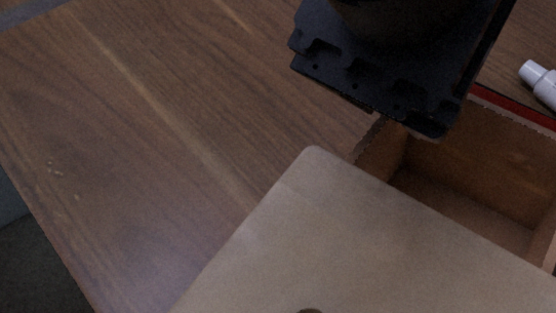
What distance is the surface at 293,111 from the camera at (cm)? 41 centimeters
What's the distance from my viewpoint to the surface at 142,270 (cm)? 35 centimeters
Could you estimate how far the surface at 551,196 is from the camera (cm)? 30 centimeters
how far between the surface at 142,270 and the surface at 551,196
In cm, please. 26 centimeters
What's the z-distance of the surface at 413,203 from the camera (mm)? 233 millimeters
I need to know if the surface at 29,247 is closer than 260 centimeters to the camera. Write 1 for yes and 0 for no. 1
